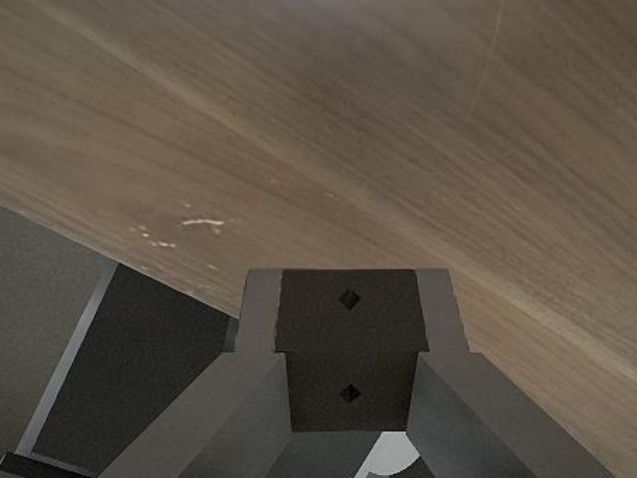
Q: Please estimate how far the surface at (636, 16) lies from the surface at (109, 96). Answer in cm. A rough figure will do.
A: 22 cm
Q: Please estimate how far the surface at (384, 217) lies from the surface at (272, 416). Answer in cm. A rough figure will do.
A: 22 cm
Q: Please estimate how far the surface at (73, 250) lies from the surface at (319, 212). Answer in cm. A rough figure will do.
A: 135 cm
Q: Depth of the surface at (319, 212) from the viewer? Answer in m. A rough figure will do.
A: 0.28 m
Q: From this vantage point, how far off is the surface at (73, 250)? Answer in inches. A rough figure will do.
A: 57 in
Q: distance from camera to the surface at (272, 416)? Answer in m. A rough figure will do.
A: 0.07 m
